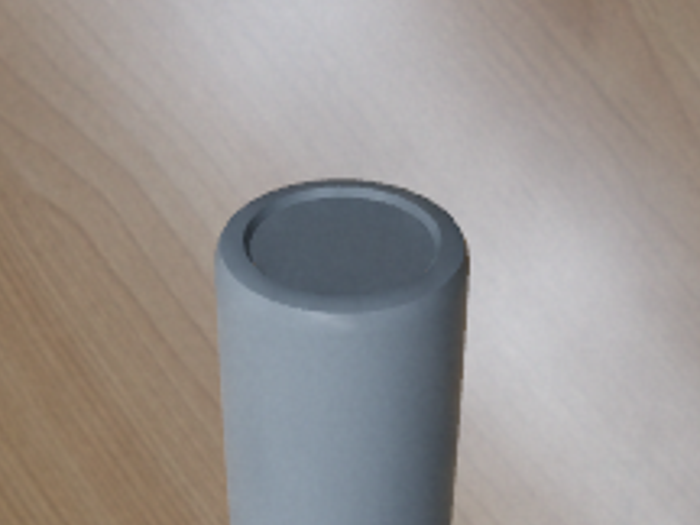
How far back from the lens is the spot at pixel column 280, row 27?
Around 32.7 cm.
Quick check: how far is the spot at pixel column 69, row 59 from the spot at pixel column 137, row 89?
Around 1.8 cm.
What's the depth of the spot at pixel column 69, row 59 in this frame?
Around 33.8 cm.
I'd like the distance from the camera to the spot at pixel column 137, row 89.
Around 33.6 cm.
Please report the distance between the lens and the spot at pixel column 380, row 406.
Around 12.9 cm.
Camera distance of the spot at pixel column 286, row 147?
Around 33.1 cm.
